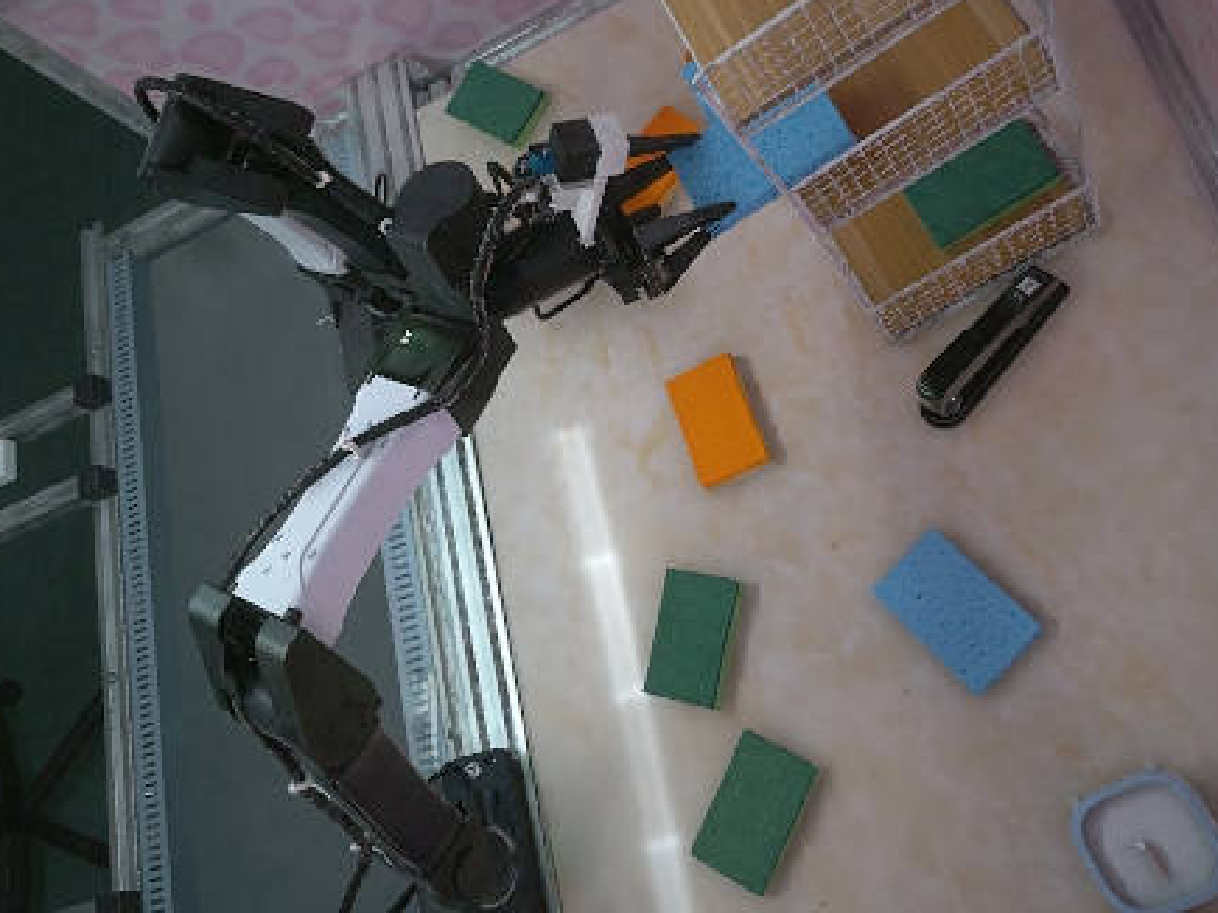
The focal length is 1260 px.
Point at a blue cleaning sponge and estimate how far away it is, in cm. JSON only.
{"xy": [964, 597], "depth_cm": 101.1}
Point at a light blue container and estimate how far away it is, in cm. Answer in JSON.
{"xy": [1121, 844], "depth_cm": 88.4}
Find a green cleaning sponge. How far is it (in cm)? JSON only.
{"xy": [754, 813], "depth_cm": 104.1}
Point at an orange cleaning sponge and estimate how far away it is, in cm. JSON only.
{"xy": [723, 424], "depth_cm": 115.1}
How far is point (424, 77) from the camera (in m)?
1.484
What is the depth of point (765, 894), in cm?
103.7
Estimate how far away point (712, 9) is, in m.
0.792
